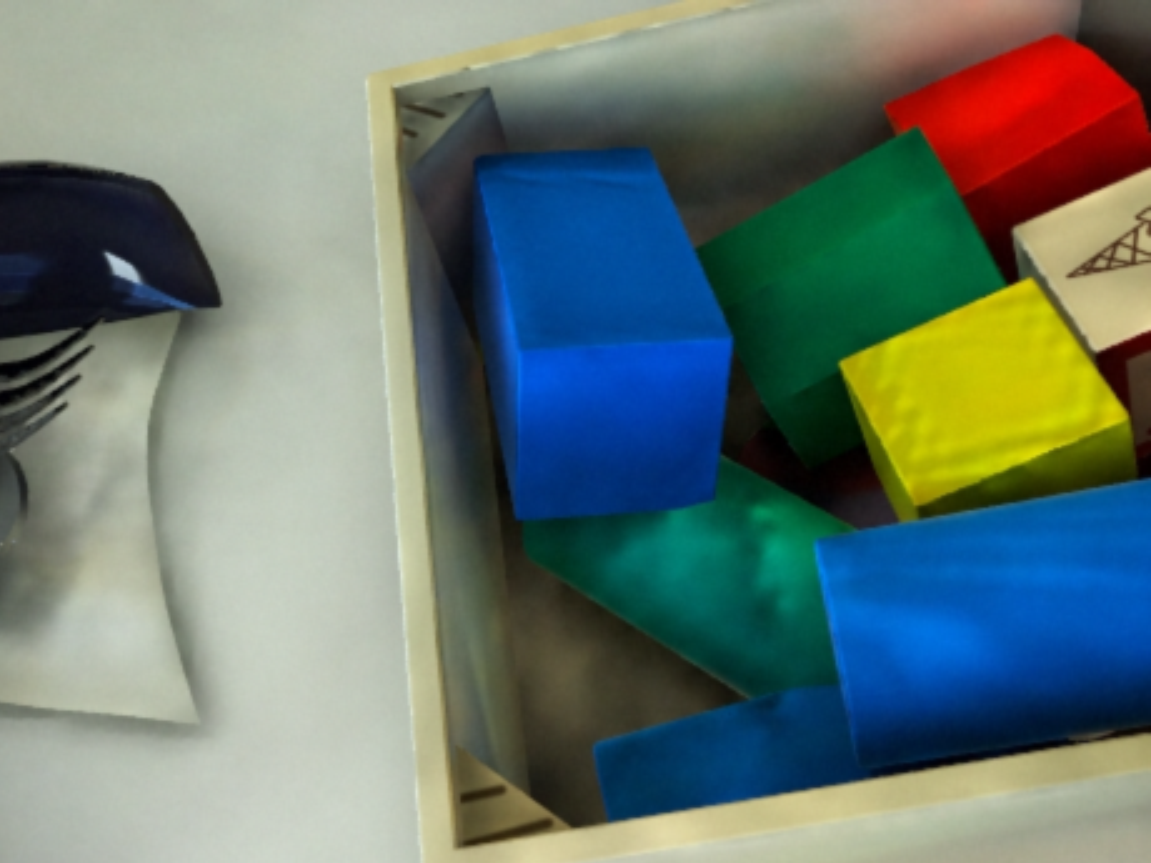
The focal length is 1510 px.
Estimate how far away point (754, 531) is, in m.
0.21
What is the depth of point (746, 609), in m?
0.21
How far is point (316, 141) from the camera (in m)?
0.32
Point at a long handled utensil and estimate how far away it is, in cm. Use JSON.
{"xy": [63, 241], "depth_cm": 29.6}
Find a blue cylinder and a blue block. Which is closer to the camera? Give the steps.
Blue cylinder: at (1009, 646), depth ≈ 17.3 cm
Blue block: at (586, 316), depth ≈ 20.4 cm
Depths: 17.3 < 20.4
Answer: blue cylinder
